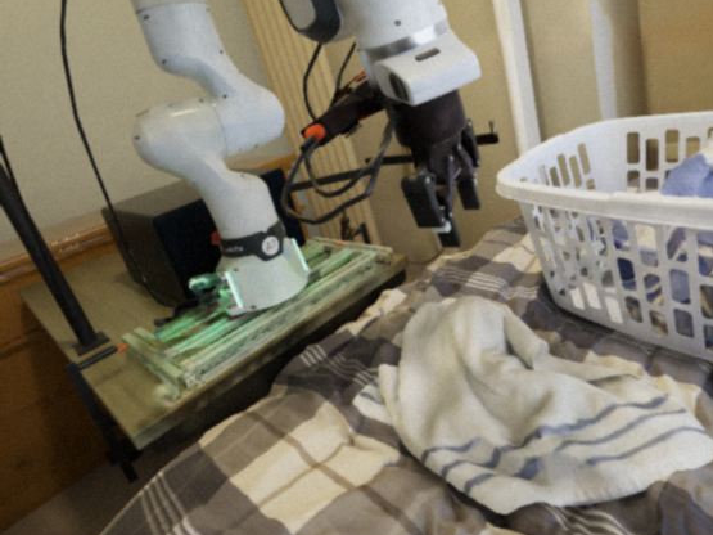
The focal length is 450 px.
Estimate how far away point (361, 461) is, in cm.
54.6
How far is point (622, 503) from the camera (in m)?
0.44
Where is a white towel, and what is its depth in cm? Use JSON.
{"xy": [481, 395], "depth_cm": 55.3}
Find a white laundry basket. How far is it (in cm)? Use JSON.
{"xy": [609, 304], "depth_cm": 75.7}
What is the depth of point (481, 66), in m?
1.84
